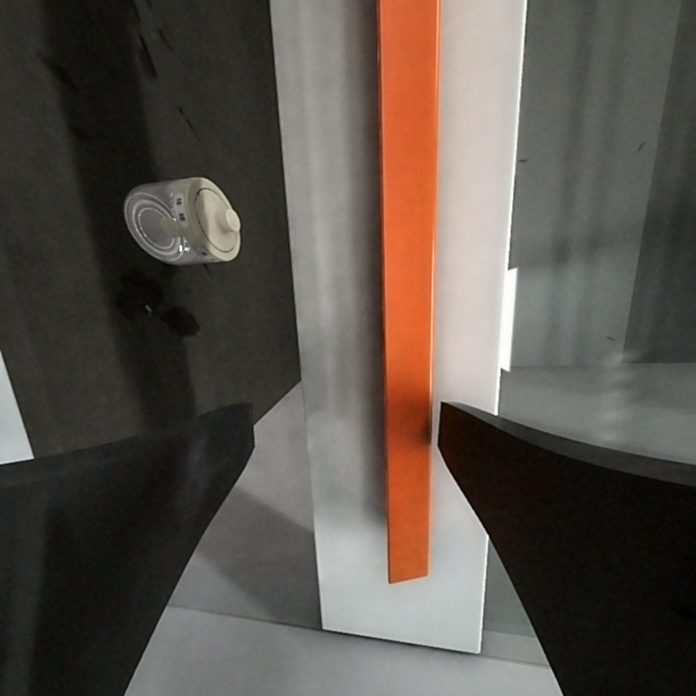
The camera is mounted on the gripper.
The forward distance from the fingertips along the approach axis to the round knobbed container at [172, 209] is 13.9 centimetres.
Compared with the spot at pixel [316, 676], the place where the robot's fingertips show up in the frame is higher.
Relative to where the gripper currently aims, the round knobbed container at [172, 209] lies 16.4 centimetres to the left and 14.2 centimetres up.
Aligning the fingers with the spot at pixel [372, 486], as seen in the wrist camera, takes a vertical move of 5.3 centimetres down.
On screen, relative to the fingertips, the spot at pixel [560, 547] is lower.
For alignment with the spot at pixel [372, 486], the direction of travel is right.
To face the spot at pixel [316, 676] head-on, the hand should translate 2.0 centimetres to the left and 18.7 centimetres down.
